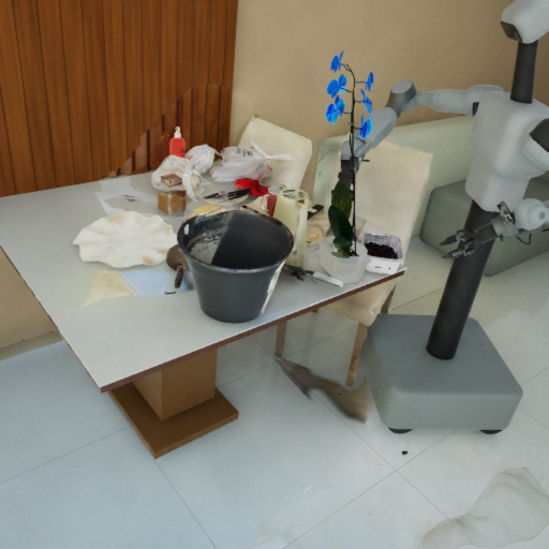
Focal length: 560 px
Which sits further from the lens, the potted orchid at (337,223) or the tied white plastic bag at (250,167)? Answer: The tied white plastic bag.
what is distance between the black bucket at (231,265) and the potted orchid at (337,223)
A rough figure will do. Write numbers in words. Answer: Thirty-seven centimetres.
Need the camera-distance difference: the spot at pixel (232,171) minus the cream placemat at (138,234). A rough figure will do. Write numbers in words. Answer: Forty-three centimetres.
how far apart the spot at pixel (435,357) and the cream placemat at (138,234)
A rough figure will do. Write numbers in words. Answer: One hundred thirty-eight centimetres.
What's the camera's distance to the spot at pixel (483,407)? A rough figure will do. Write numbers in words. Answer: Two hundred thirty-five centimetres.
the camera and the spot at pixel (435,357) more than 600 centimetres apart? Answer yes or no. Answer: No.
